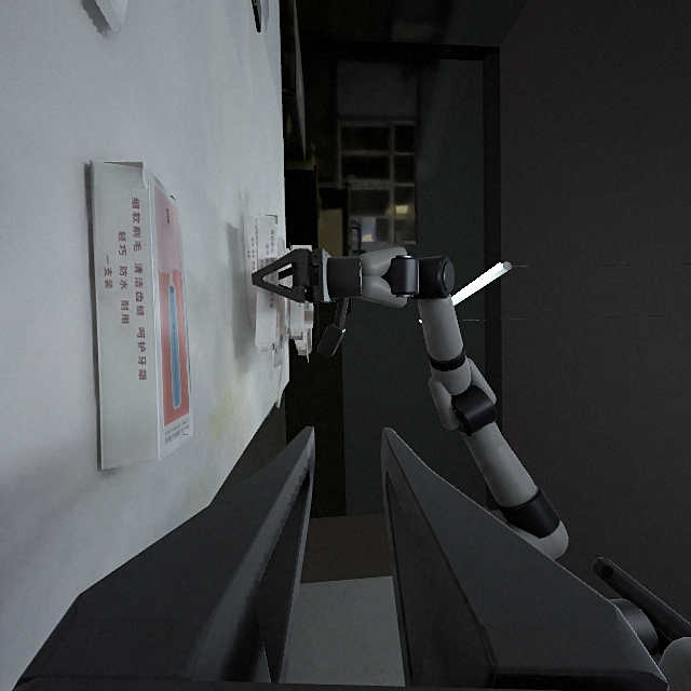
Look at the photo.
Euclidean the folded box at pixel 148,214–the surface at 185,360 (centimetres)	9.6
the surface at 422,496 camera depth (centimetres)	6.3
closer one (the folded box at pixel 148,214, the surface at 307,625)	folded box at pixel 148,214
